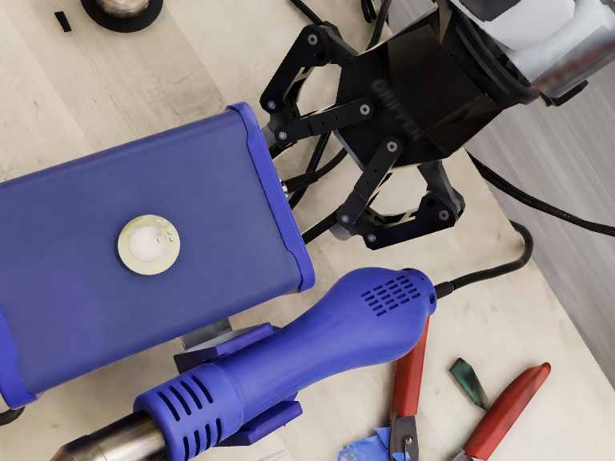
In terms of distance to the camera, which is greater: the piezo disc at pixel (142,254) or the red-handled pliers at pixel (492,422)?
the red-handled pliers
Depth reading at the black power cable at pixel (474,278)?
17.5 in
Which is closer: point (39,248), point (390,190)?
point (39,248)
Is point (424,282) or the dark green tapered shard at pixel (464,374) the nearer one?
point (424,282)
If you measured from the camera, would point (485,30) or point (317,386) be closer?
point (485,30)
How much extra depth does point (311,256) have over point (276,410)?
5.2 in
